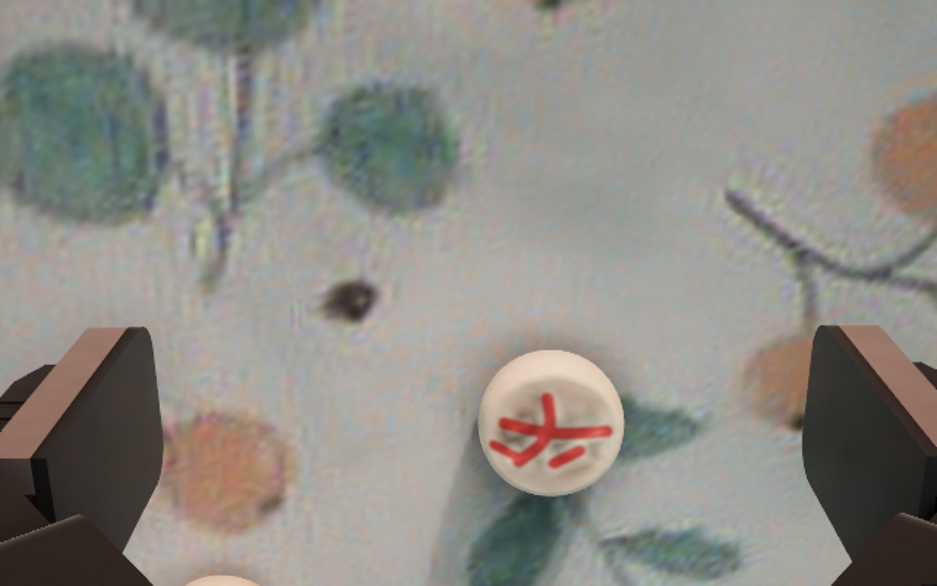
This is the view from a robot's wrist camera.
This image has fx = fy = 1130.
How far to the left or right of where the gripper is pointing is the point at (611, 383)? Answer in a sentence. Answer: Lining my fingers up with the point at (611, 383) takes a sideways move of 0.022m to the right.
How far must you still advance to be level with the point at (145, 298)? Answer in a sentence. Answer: Counting only the direction the gripper points, the point at (145, 298) is ahead of the jaw tips by 0.036m.
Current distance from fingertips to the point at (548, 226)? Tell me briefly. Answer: Straight-line range from the fingertips to the point at (548, 226): 0.039m.
